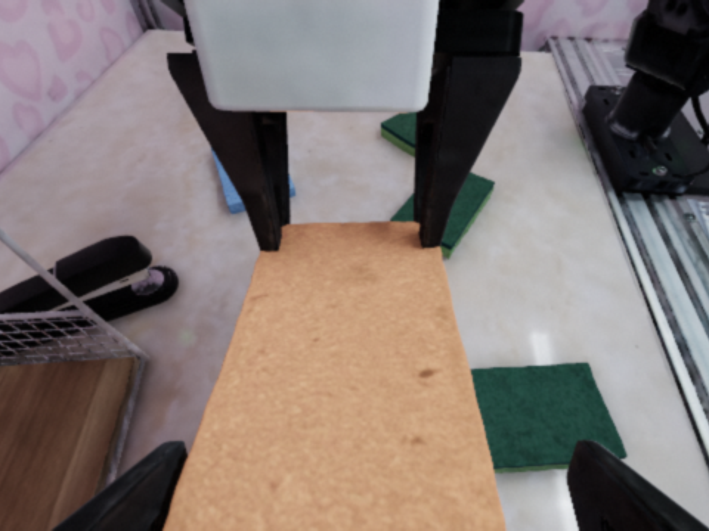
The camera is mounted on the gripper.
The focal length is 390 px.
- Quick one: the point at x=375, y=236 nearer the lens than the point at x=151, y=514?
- No.
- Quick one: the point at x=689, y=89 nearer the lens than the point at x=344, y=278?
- No.
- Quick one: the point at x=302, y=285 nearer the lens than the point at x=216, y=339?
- Yes.
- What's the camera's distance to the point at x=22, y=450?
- 276 millimetres.
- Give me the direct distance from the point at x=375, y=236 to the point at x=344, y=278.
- 27 millimetres.
